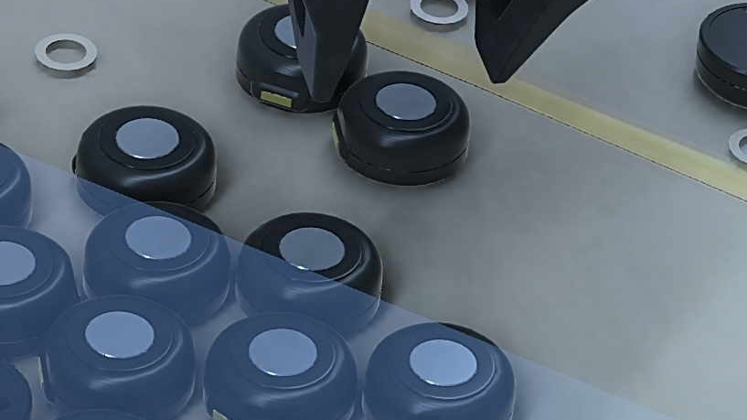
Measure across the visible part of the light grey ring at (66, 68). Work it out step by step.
Actual span ~ 1.4 cm
Edge pixels: (34, 52), (96, 52)
Apparent span = 96 - 34 = 62 px
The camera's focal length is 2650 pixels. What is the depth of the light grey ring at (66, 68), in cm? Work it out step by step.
Depth = focal length * actual span / apparent span = 2650 * 1.4 / 62 = 59.8 cm
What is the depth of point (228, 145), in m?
0.582
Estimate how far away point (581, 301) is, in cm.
55.3
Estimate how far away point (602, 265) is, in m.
0.563
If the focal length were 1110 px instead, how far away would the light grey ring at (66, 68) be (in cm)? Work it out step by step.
Depth = focal length * actual span / apparent span = 1110 * 1.4 / 62 = 25.1 cm
